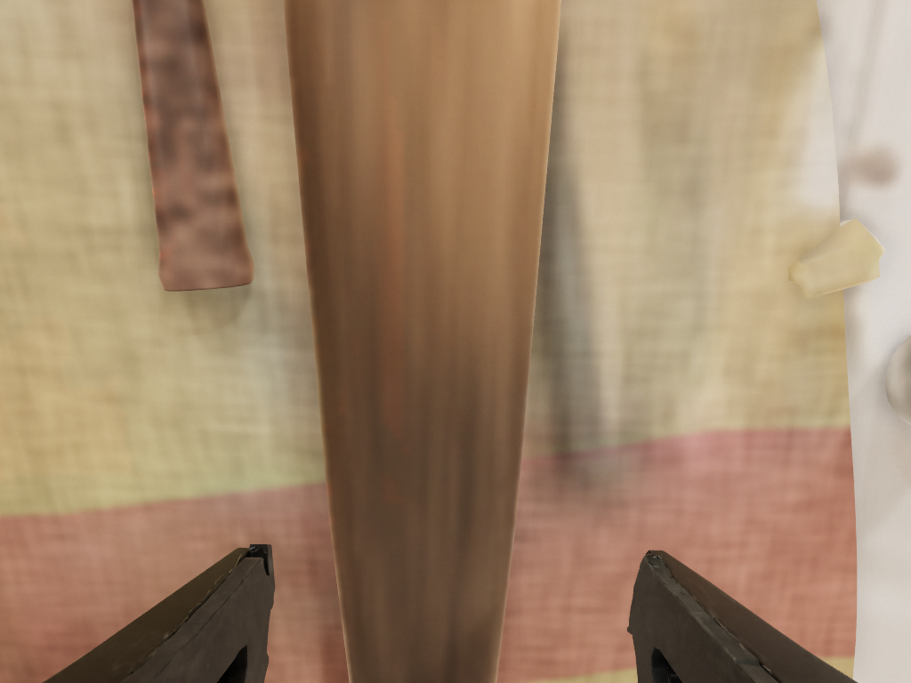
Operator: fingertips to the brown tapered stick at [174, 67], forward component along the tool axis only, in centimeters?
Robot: 4.4cm
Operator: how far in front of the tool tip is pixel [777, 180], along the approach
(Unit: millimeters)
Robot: 54mm
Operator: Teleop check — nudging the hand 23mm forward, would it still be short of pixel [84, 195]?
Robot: yes
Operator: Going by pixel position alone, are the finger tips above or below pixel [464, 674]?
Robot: above
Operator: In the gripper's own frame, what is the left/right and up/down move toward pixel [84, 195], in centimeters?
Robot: 7.4cm left, 5.0cm up
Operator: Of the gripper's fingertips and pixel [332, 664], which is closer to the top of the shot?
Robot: the gripper's fingertips
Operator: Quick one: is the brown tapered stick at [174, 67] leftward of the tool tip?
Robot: yes
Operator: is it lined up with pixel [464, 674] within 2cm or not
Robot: no
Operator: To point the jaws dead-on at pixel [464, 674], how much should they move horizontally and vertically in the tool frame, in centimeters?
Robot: 0.3cm right, 4.2cm down
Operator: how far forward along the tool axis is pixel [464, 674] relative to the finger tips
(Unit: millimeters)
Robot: 17mm
